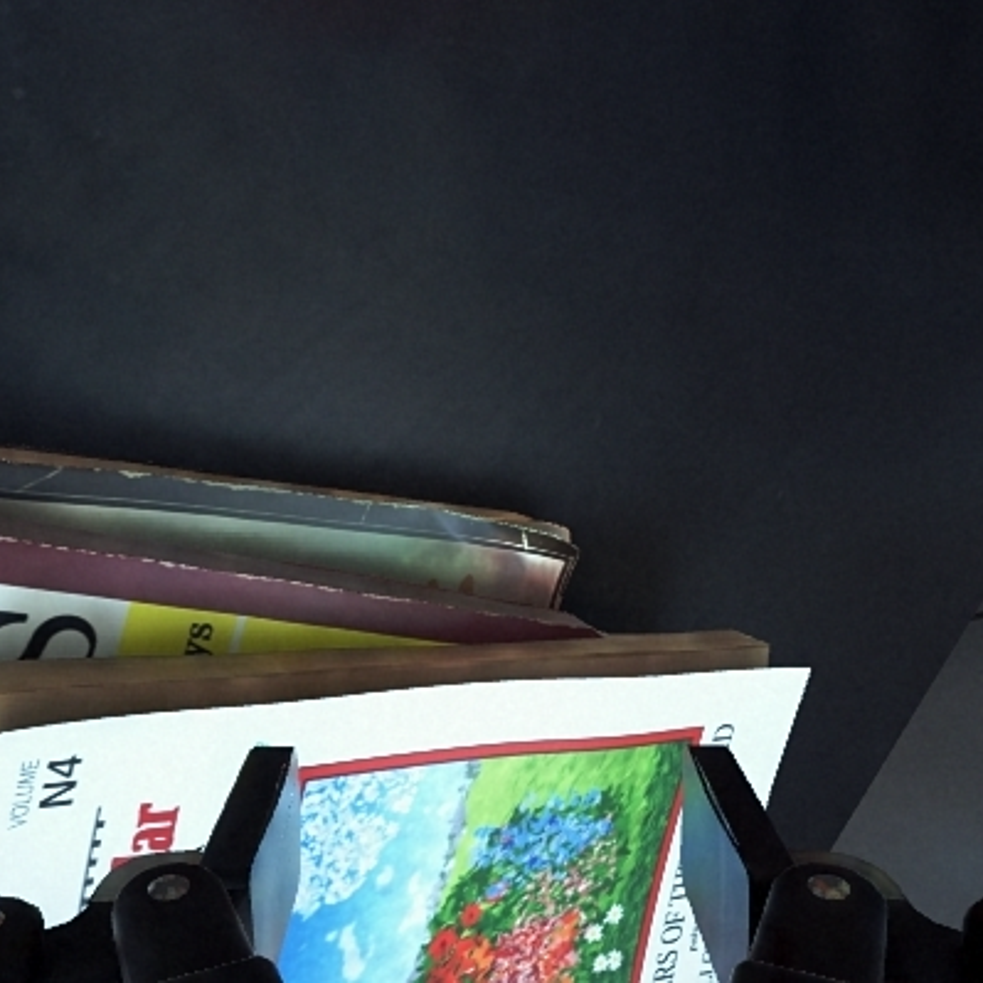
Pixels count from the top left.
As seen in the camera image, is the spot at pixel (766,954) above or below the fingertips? Below
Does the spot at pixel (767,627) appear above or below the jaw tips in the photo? Above
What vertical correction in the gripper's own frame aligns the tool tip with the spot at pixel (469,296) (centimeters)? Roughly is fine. 7 centimeters up
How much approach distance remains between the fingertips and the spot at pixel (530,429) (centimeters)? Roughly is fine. Approximately 12 centimeters
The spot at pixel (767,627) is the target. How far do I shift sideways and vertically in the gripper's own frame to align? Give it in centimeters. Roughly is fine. 9 centimeters right, 3 centimeters down
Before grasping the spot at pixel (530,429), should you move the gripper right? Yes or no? Yes
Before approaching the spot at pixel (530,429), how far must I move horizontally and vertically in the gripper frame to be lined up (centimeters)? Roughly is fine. 1 centimeter right, then 4 centimeters up
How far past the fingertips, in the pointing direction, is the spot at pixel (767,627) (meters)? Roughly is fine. Approximately 0.18 meters
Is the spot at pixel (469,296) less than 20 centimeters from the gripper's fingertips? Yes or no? Yes
